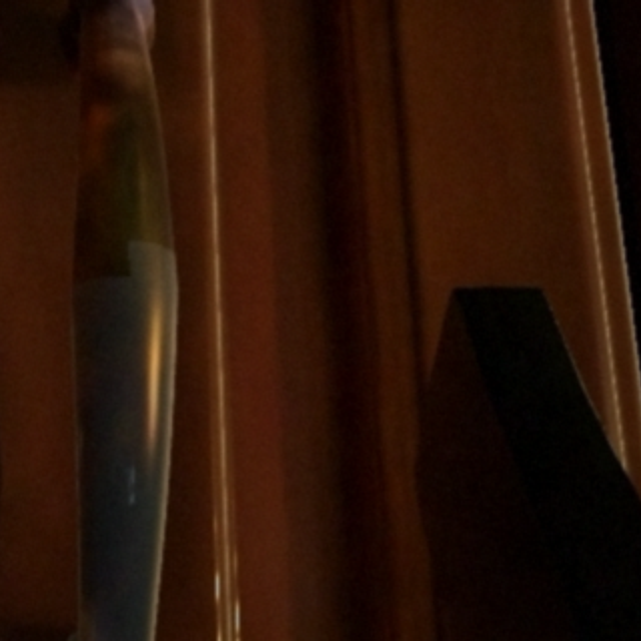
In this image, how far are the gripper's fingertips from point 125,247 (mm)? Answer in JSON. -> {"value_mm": 20}
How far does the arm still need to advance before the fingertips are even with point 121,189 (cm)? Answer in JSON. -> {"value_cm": 2.5}
